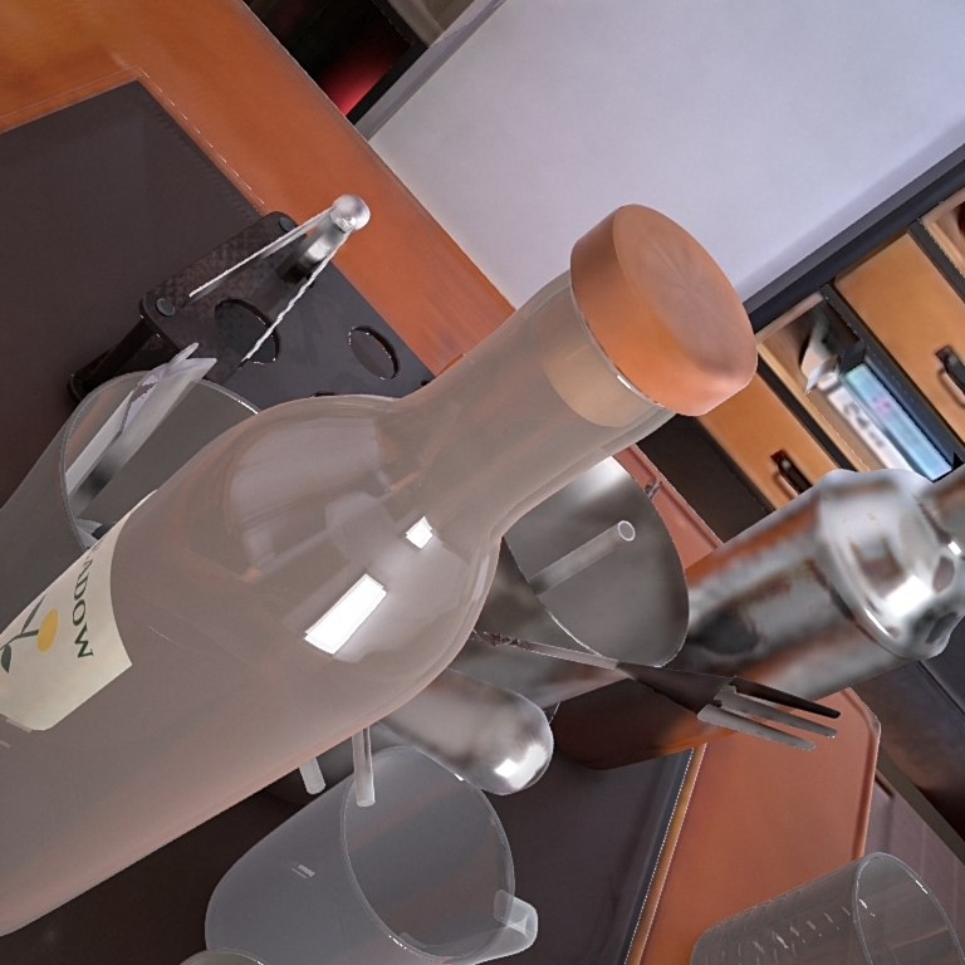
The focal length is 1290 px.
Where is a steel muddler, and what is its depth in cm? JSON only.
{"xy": [513, 739], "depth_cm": 30.6}
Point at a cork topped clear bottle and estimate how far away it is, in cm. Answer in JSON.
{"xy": [187, 638], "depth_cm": 26.9}
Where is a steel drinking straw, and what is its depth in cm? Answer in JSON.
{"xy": [591, 554], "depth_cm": 36.8}
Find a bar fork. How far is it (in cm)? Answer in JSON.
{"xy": [681, 690], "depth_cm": 31.2}
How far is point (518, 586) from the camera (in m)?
0.39
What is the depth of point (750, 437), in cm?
195.1
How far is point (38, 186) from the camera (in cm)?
57.3
